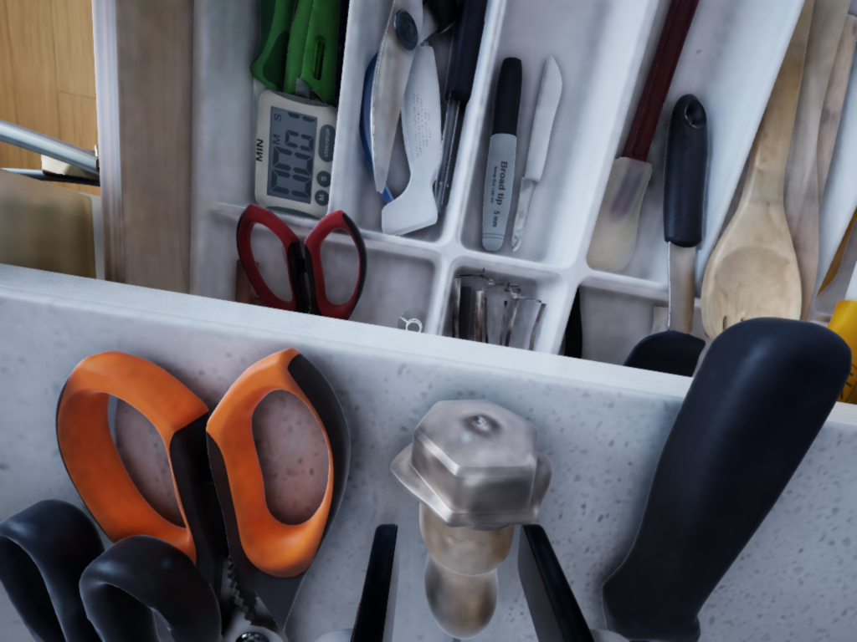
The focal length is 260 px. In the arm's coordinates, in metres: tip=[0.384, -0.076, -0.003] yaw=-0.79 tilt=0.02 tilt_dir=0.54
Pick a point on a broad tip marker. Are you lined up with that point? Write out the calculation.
Broad tip marker: at (503, 117)
Going straight down, the gripper lands at: (454, 518)
Gap right in the image ≈ 0.048 m
Gap up in the image ≈ 0.212 m
Image right, in the arm's axes = (cos(yaw), sin(yaw)) = (cos(-0.79), sin(-0.79)) = (0.704, -0.710)
Image up, in the arm's axes = (-sin(yaw), cos(yaw)) = (0.710, 0.704)
Move = gap right × image right + gap up × image up = 0.048 × (0.704, -0.710) + 0.212 × (0.710, 0.704) = (0.184, 0.115) m
New position = tip + move = (0.384, -0.076) + (0.184, 0.115) = (0.568, 0.039) m
Distance to move = √(0.184² + 0.115²) = 0.217 m
Lined up (within 0.02 m)? 0.217 ≥ 0.02, so no
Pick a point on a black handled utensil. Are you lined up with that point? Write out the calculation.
Black handled utensil: at (675, 352)
Going straight down, the gripper lands at: (454, 518)
Gap right in the image ≈ 0.182 m
Gap up in the image ≈ 0.033 m
Image right, in the arm's axes = (cos(yaw), sin(yaw)) = (cos(-0.79), sin(-0.79)) = (0.704, -0.710)
Image up, in the arm's axes = (-sin(yaw), cos(yaw)) = (0.710, 0.704)
Move = gap right × image right + gap up × image up = 0.182 × (0.704, -0.710) + 0.033 × (0.710, 0.704) = (0.152, -0.106) m
New position = tip + move = (0.384, -0.076) + (0.152, -0.106) = (0.536, -0.182) m
Distance to move = √(0.152² + (-0.106)²) = 0.185 m
Lined up (within 0.02 m)? 0.185 ≥ 0.02, so no
